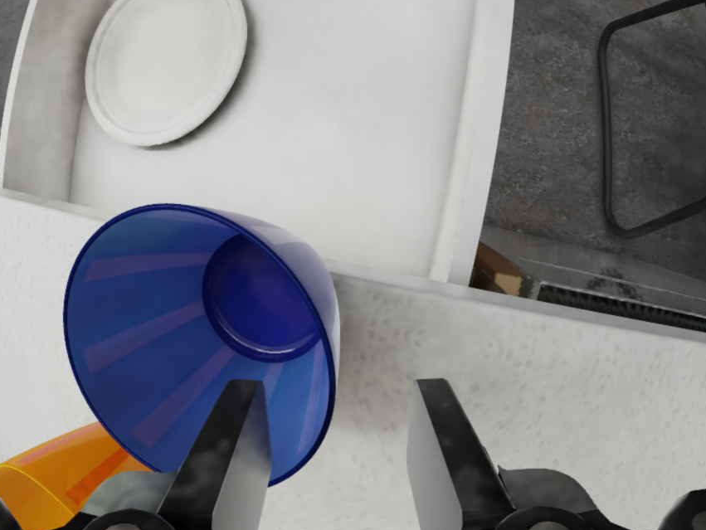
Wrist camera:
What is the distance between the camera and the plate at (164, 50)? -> 0.309 metres
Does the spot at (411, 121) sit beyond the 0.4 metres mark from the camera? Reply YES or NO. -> NO
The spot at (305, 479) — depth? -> 0.184 metres
